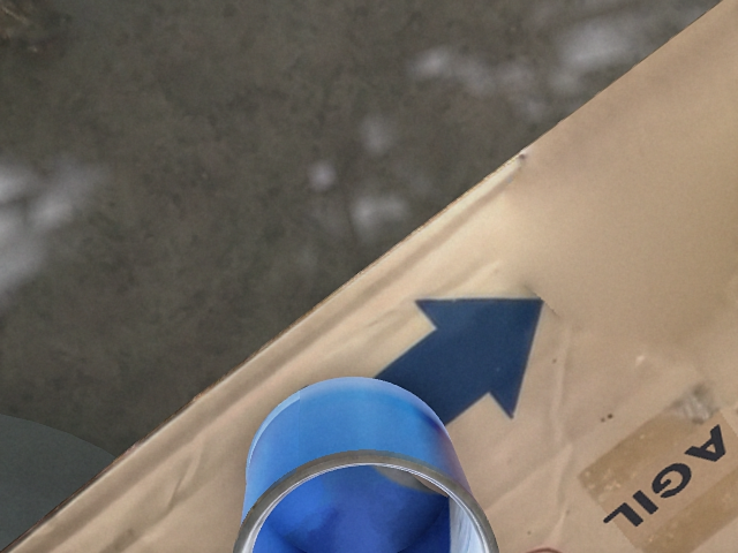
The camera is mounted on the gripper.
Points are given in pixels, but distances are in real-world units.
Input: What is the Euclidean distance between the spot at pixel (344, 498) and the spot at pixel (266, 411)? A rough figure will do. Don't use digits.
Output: four centimetres
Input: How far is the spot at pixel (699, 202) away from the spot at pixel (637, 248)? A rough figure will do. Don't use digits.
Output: two centimetres
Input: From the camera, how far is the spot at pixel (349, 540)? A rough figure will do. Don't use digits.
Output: twenty-eight centimetres
